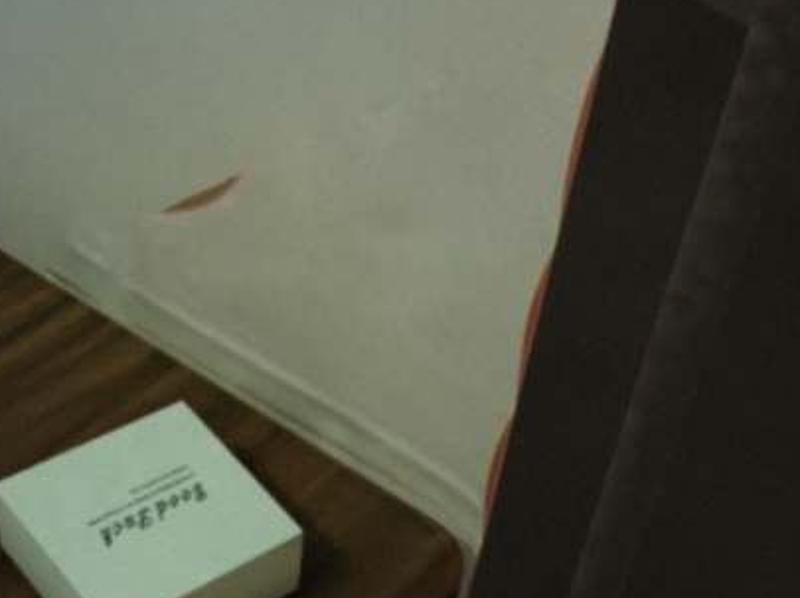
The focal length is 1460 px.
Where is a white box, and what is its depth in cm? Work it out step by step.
Position in the image: (109, 555)
Endpoints: (41, 594), (252, 477)
Apparent size = √((252 − 41)² + (594 − 477)²) = 241 px
True size ≈ 8.4 cm
Distance from the camera = focal length × true size ÷ apparent size = 1460 × 8.4 ÷ 241 = 50.9 cm
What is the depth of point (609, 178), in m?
2.010
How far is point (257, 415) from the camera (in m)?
0.609
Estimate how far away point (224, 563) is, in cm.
51.4
